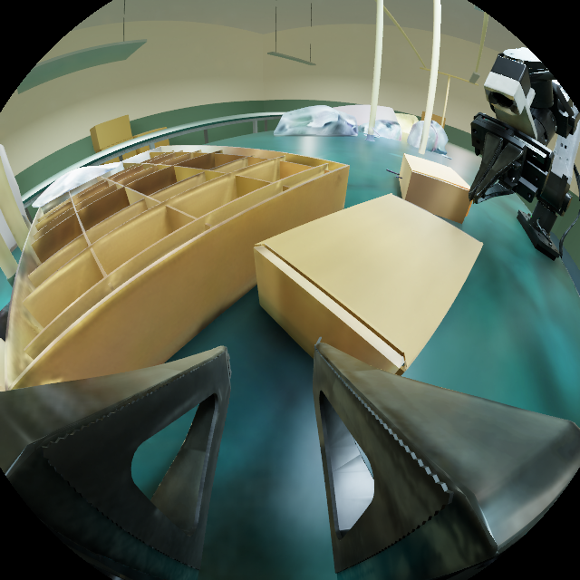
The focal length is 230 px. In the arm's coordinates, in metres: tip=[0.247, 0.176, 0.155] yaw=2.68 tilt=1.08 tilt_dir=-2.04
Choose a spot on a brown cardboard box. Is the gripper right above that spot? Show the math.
Brown cardboard box: at (388, 313)
Where the gripper would land: (277, 407)
Offset right in the image: about 0.052 m
Offset up in the image: about 0.026 m
Image right, in the arm's axes = (cos(yaw), sin(yaw)) = (cos(2.68), sin(2.68)) = (-0.895, 0.445)
Image up, in the arm's axes = (-sin(yaw), cos(yaw)) = (-0.445, -0.895)
Move = offset right * image right + offset up * image up = 0.052 * (-0.895, 0.445) + 0.026 * (-0.445, -0.895) = (-0.058, 0.000) m
New position = tip + move = (0.247, 0.176) + (-0.058, 0.000) = (0.189, 0.176) m
Distance to move = sqrt((-0.058)^2 + 0.000^2) = 0.058 m
Lined up (within 0.02 m)? 0.058 >= 0.02, so no
